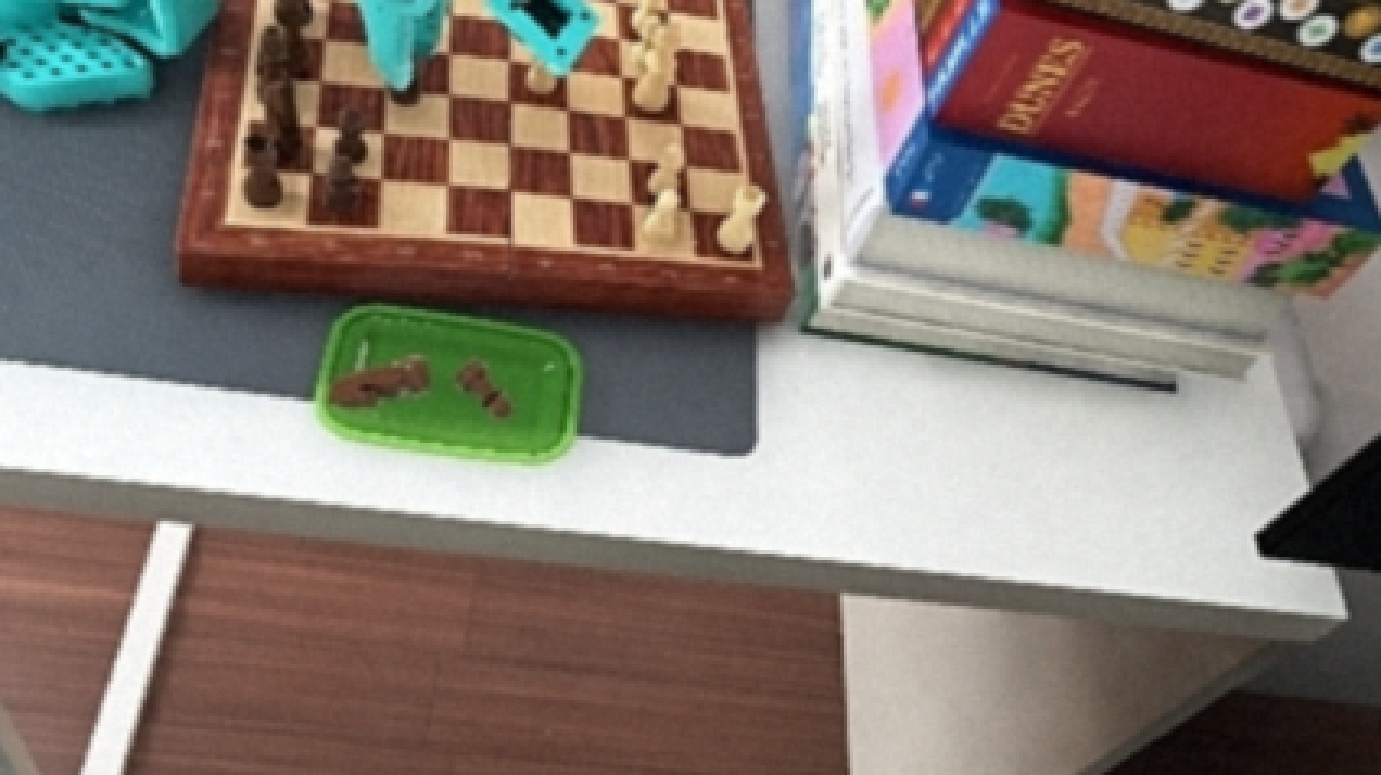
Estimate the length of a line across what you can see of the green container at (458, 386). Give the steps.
Real size ~ 11.3 cm
Endpoints: (322, 367), (579, 403)
Apparent size = sqrt((579 - 322)**2 + (403 - 367)**2) = 260 px
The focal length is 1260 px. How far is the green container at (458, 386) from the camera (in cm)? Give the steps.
Distance = focal length * real size / apparent size = 1260 * 11.3 / 260 = 54.8 cm
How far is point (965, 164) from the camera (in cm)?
55.2
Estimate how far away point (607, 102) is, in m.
0.680
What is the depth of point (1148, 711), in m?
0.798
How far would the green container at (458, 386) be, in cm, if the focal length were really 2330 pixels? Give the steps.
Distance = focal length * real size / apparent size = 2330 * 11.3 / 260 = 101.3 cm
